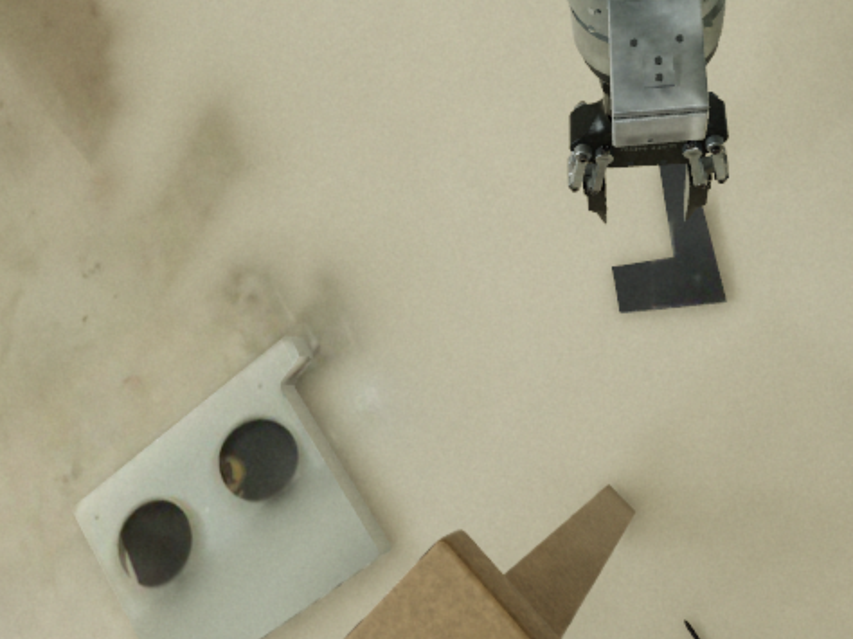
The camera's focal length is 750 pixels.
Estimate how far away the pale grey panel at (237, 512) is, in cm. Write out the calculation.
Real size ≈ 27.3 cm
Edges: (117, 596), (331, 448)
Size in the image = √((331 - 117)² + (596 - 448)²) = 260 px
Distance from the camera = focal length · real size / size in the image = 750 · 27.3 / 260 = 78.8 cm
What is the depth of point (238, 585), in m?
0.74
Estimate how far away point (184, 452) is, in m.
0.77
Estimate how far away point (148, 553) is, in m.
0.77
